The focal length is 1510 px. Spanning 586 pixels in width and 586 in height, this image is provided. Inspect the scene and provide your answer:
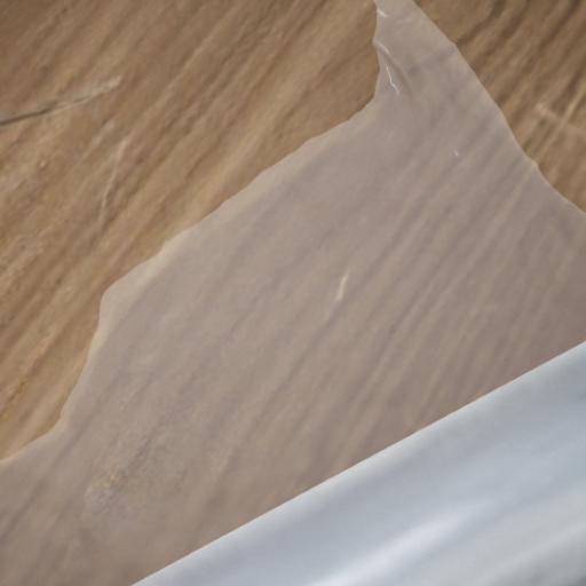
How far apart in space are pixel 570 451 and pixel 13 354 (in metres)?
0.141

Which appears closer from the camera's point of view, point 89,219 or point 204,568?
point 204,568

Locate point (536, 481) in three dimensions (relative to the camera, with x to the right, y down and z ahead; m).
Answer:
(0.044, 0.034, 0.274)

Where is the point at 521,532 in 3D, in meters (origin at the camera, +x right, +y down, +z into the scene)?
(0.041, 0.043, 0.271)

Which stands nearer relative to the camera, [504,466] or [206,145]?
[504,466]

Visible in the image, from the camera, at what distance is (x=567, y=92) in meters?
0.408

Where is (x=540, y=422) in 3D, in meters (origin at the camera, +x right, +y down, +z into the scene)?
(0.046, 0.024, 0.281)

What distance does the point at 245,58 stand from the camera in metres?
0.423

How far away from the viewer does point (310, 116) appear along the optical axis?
406mm

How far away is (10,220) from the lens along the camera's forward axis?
0.385m

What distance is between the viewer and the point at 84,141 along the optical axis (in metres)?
0.404

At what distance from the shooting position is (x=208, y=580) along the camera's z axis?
263 mm

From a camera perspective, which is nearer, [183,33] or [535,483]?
[535,483]

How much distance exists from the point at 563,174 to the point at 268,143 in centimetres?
7.7

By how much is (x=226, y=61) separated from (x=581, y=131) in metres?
0.101

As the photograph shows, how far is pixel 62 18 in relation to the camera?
43.9 cm

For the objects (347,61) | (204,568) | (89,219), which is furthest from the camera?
(347,61)

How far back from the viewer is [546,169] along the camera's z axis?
388 millimetres

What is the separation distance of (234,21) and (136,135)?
0.174 ft

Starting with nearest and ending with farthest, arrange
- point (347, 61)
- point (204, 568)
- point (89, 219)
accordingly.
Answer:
point (204, 568), point (89, 219), point (347, 61)

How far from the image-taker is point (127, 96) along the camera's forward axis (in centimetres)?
41.5

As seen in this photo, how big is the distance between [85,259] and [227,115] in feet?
0.202

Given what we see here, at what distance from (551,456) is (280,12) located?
201mm
